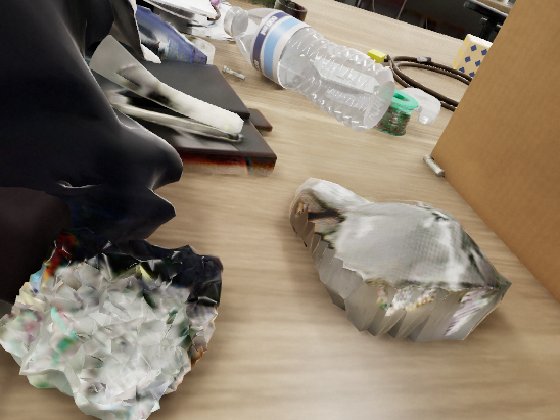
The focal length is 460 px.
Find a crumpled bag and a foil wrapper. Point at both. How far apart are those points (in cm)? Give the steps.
Crumpled bag: pixel (381, 283), depth: about 22.3 cm
Foil wrapper: pixel (85, 346), depth: about 16.0 cm
Difference in the image plane: about 11.8 cm
Depth difference = 22.3 - 16.0 = 6.3 cm
Distance = sqrt(difference in the image plane^2 + depth difference^2) = sqrt(11.8^2 + 6.3^2) = 13.4 cm
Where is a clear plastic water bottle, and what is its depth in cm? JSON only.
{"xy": [351, 87], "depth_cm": 41.1}
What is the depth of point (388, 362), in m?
0.23
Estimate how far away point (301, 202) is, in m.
0.28
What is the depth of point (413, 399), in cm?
21.7
